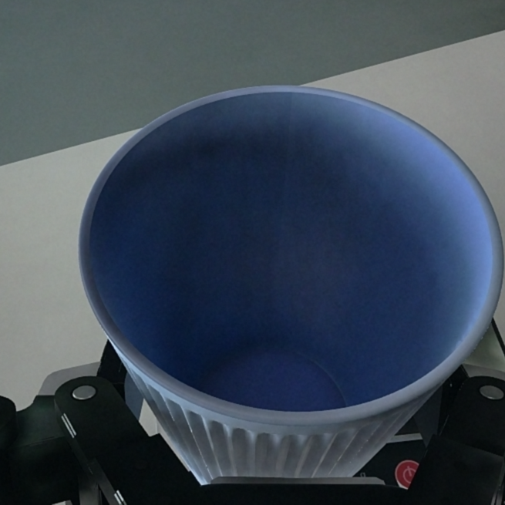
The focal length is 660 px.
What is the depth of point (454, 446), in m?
0.114
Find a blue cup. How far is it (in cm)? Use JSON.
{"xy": [269, 225], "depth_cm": 18.6}
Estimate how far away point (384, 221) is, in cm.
16.7
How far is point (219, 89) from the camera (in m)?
1.561
